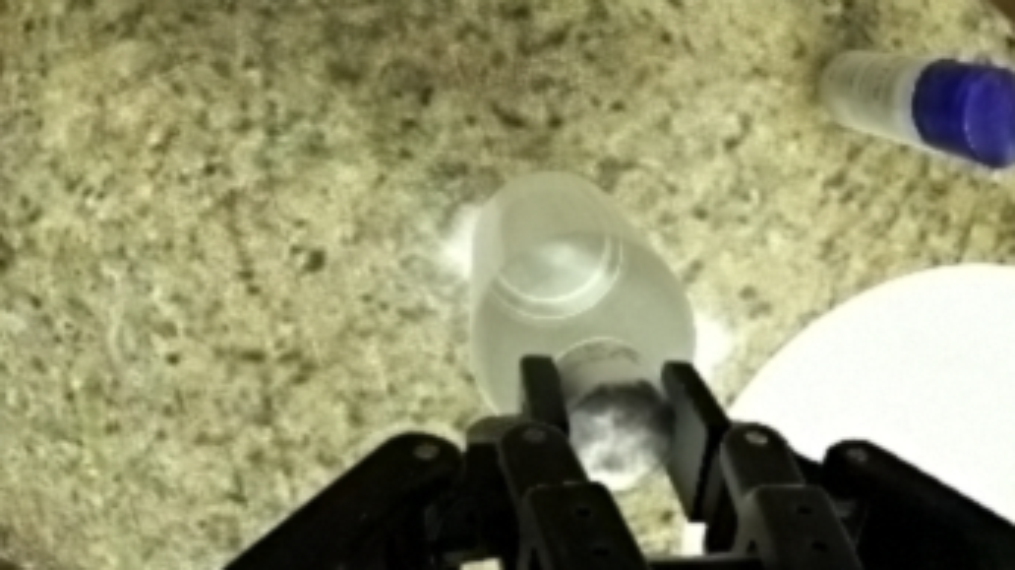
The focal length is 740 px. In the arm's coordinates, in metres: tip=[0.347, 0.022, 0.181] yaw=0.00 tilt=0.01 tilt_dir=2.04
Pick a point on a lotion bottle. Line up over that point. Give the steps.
Lotion bottle: at (860, 84)
Where the gripper would land: (550, 249)
Gap right in the picture ≈ 0.126 m
Gap up in the picture ≈ 0.083 m
Picture right, in the arm's axes = (cos(yaw), sin(yaw)) = (cos(0.00), sin(0.00)) = (1.000, 0.000)
Picture up, in the arm's axes = (-sin(yaw), cos(yaw)) = (0.000, 1.000)
Move = gap right · picture right + gap up · picture up = 0.126 · (1.000, 0.000) + 0.083 · (0.000, 1.000) = (0.126, 0.083) m
Goal = tip + move = (0.347, 0.022) + (0.126, 0.083) = (0.473, 0.105) m
Length of the move = √(0.126² + 0.083²) = 0.151 m
Already lined up (within 0.02 m)? 0.151 ≥ 0.02, so no
